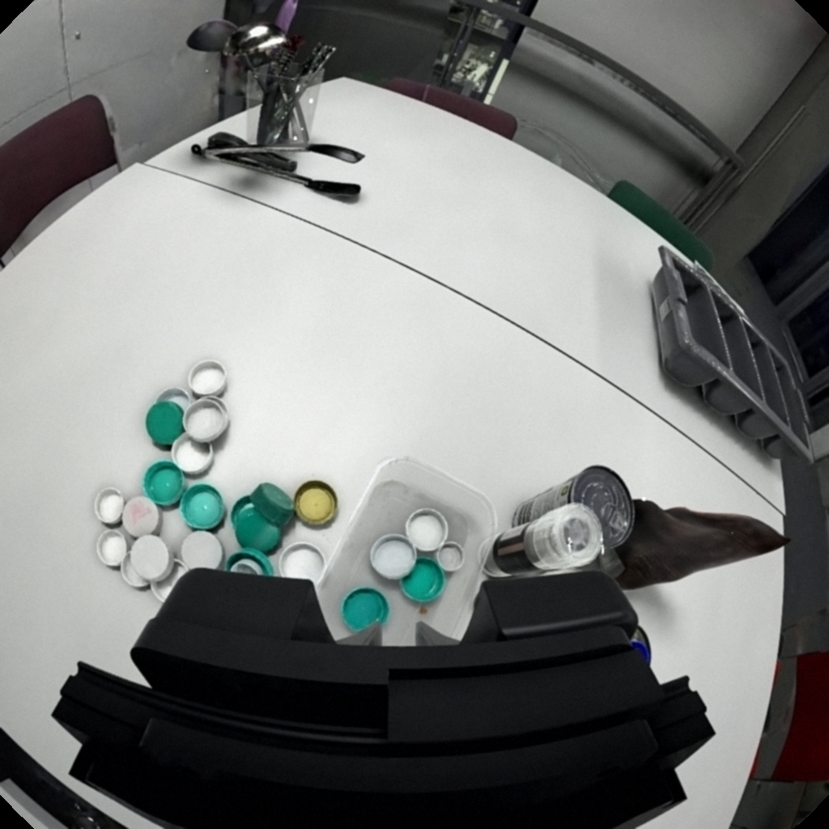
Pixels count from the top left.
gap between jaw tips and the white cap at pixel (420,533)? Round it. Answer in a sentence.
The gap is 21 centimeters.
I need the distance between the fingertips and point (147,546). Round it. Tell me briefly.
approx 25 centimeters
From this vantage point, how far off is point (639,561)? Round it. Answer in a sentence.
The depth is 34 centimeters.
